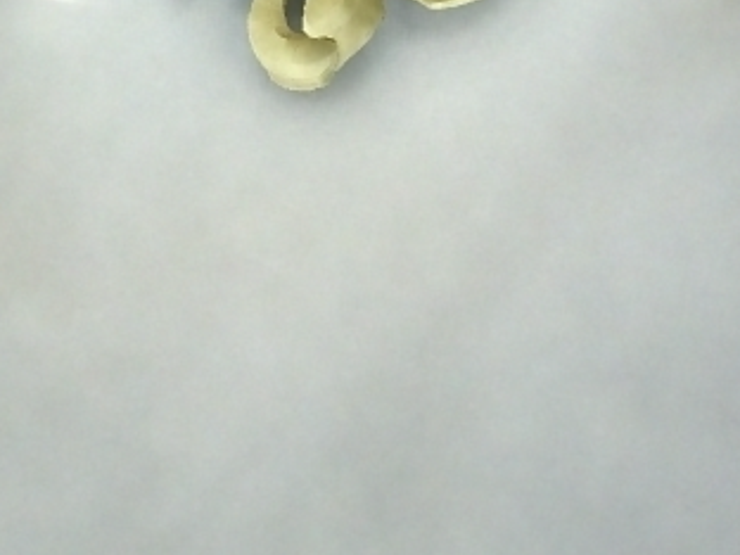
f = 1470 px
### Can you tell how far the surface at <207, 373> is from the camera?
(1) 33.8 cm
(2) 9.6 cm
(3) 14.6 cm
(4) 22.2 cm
4

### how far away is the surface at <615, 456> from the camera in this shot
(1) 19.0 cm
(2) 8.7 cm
1

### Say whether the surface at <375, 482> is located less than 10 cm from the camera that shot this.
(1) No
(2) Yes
1

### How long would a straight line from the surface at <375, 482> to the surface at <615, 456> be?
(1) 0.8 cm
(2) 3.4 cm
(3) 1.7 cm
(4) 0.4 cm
2

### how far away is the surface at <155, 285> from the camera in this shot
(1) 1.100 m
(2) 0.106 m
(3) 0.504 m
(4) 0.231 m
4

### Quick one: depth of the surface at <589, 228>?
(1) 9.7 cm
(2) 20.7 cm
2

